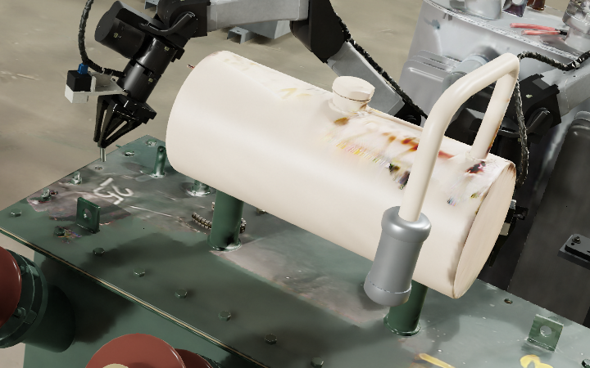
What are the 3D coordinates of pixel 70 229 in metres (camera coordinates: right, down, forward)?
(-0.340, 0.069, 1.526)

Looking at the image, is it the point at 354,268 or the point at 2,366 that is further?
the point at 2,366

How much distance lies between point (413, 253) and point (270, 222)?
572 mm

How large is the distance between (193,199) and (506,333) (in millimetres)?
544

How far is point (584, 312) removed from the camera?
98.70 inches

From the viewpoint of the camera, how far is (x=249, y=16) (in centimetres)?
165.8

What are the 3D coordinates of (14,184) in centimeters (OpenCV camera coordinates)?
(-89.1, 0.1, 320.5)

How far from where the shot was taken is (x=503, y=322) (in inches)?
58.82

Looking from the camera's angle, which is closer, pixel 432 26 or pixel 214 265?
pixel 214 265

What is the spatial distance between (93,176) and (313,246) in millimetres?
389

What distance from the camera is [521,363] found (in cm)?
141.4

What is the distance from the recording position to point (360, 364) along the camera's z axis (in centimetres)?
135.6

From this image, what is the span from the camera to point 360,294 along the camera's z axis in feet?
4.91

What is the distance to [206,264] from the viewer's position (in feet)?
4.93

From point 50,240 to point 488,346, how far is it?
65.7cm

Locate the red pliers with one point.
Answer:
(543, 32)

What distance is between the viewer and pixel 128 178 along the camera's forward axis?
1.69m

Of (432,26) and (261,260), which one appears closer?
(261,260)
